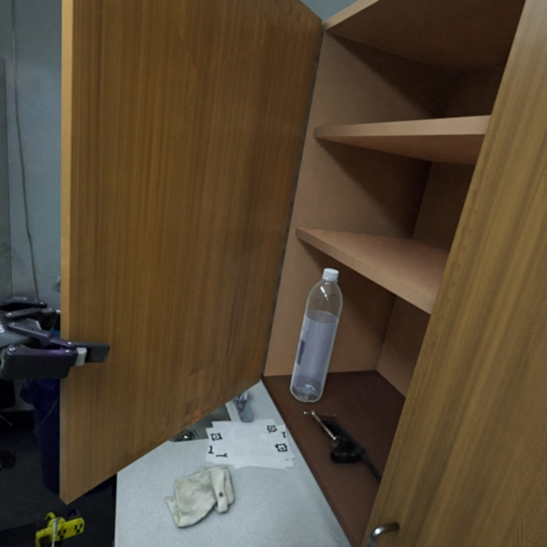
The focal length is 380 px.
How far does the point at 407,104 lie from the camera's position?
793 millimetres

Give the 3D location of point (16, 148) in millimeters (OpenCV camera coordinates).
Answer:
(-1312, -639, 1922)

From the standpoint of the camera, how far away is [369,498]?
59.8 centimetres

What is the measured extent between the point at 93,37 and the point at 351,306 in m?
0.723

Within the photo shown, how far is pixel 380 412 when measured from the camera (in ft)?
2.706

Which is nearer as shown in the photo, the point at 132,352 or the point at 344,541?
the point at 132,352

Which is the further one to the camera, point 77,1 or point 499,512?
point 77,1

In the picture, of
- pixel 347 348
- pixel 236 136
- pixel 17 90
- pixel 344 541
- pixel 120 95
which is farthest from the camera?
pixel 17 90

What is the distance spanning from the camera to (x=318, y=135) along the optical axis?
724mm

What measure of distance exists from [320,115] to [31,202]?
1892 mm

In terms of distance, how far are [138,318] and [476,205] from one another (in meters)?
0.440

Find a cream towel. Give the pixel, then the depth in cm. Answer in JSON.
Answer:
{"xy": [201, 501], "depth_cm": 110.0}

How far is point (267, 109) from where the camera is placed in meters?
0.631

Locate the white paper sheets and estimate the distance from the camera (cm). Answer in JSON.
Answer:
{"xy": [251, 440], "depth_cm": 140.1}

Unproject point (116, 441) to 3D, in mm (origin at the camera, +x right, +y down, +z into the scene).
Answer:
(-237, 253, 567)

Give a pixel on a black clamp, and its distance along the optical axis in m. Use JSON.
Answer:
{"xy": [347, 444], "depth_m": 0.675}

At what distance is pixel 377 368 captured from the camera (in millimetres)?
1002

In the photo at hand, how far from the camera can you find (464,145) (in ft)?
1.628

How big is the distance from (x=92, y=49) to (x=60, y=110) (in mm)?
1900

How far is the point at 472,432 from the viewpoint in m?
0.338

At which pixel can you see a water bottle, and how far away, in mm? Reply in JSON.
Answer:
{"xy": [312, 341], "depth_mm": 770}
